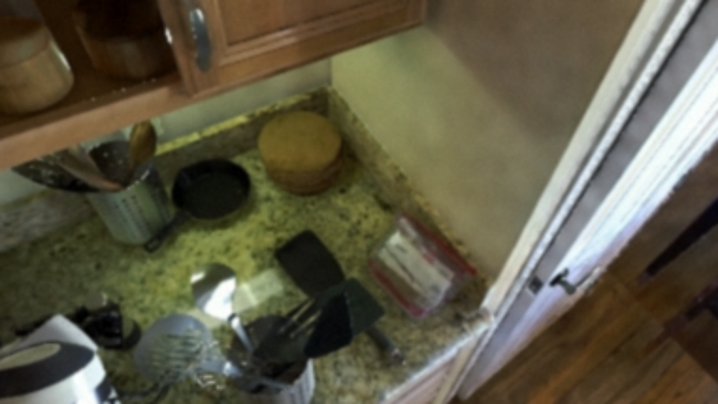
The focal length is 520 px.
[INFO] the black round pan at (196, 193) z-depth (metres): 1.186
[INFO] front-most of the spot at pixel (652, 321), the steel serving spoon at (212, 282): steel serving spoon at (212, 282)
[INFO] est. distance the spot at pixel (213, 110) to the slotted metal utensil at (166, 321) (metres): 0.514
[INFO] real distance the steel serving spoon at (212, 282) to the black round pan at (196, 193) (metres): 0.422
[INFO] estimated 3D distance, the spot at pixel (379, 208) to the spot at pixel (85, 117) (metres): 0.664
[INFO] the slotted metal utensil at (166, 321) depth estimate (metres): 0.773
